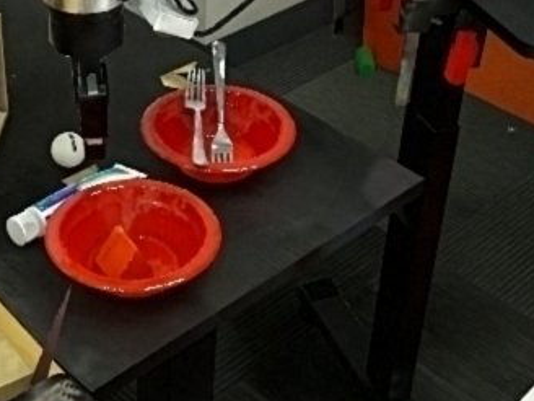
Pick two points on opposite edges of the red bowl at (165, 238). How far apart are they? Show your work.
Real size ≈ 17.6 cm
Edge pixels: (44, 238), (221, 238)
Apparent size = 221 - 44 = 177 px
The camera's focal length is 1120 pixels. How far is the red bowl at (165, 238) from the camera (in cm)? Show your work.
Distance from the camera = focal length * real size / apparent size = 1120 * 17.6 / 177 = 111.4 cm
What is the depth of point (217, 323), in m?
1.117
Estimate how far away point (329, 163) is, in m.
1.310
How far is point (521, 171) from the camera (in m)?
2.583
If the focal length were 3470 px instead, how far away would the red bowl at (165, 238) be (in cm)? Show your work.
Distance from the camera = focal length * real size / apparent size = 3470 * 17.6 / 177 = 345.0 cm
